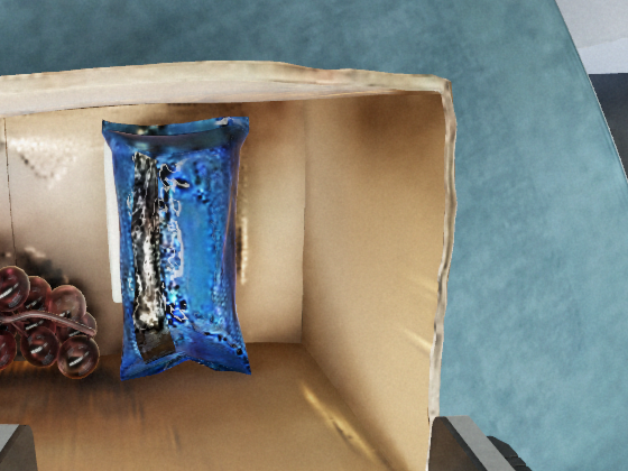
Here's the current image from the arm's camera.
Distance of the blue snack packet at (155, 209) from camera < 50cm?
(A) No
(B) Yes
(B)
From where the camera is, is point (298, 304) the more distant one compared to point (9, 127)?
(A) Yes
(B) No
(A)
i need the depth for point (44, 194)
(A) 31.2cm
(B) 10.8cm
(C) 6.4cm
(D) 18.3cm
(A)
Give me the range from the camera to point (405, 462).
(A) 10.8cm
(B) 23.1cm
(B)
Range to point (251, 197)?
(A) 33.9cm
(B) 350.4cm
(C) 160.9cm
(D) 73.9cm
(A)
